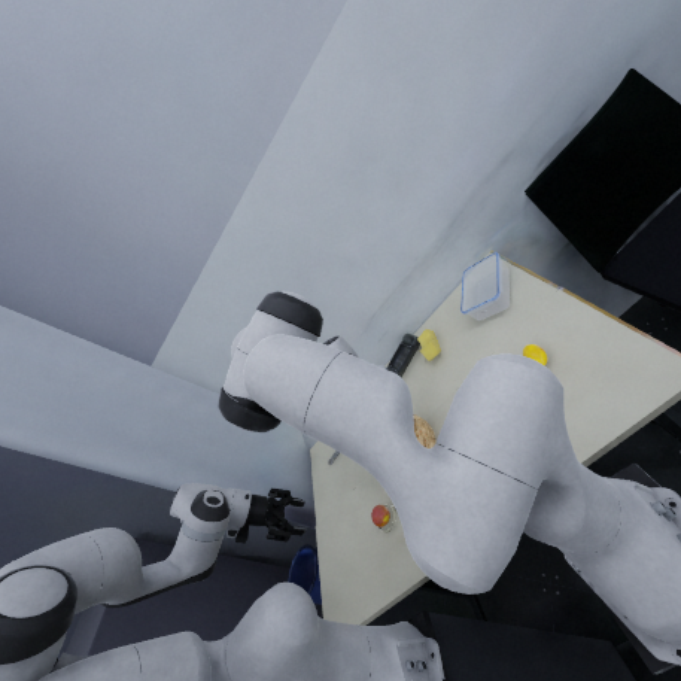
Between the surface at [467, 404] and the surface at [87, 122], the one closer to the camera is the surface at [467, 404].
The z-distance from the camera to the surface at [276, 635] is 0.464 meters.
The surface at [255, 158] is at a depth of 1.048 meters.
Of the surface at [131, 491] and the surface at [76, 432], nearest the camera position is the surface at [76, 432].
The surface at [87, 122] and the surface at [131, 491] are 1.525 meters apart.
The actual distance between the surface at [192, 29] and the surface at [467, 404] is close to 1.105 meters.
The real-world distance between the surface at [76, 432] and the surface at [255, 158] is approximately 1.006 meters.
